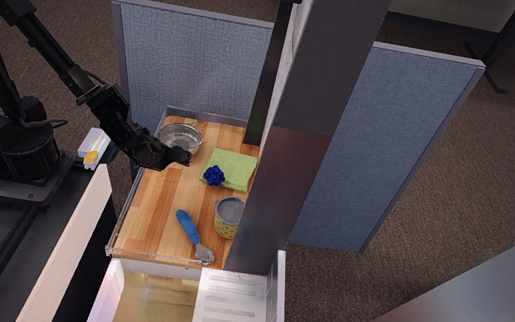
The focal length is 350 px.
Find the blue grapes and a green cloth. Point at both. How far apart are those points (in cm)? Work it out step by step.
Blue grapes: pixel (215, 173), depth ≈ 72.9 cm
Green cloth: pixel (239, 176), depth ≈ 77.2 cm
Gap in the image plane ≈ 4.8 cm
Depth gap = 77.2 − 72.9 = 4.3 cm
Distance = √(gap in the image plane² + depth gap²) = √(4.8² + 4.3²) = 6.4 cm
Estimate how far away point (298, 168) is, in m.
0.426
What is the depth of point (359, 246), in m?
1.300
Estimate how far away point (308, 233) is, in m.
1.256
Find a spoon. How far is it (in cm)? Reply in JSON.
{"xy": [184, 221], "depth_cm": 66.8}
